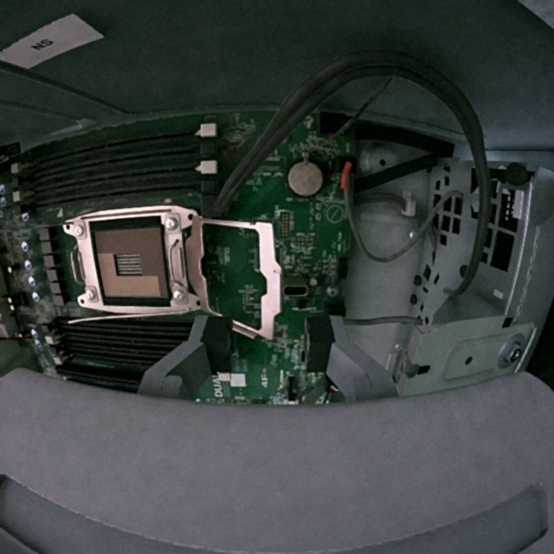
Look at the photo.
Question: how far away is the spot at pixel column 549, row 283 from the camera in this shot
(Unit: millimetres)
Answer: 100

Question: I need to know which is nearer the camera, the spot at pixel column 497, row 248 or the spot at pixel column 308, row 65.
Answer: spot at pixel column 308, row 65

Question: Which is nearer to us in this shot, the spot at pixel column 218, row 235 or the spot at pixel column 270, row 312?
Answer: spot at pixel column 270, row 312

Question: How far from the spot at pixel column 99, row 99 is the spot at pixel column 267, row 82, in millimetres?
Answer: 78

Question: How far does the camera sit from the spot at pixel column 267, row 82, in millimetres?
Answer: 99

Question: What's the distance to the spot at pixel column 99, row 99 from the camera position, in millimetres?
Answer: 91

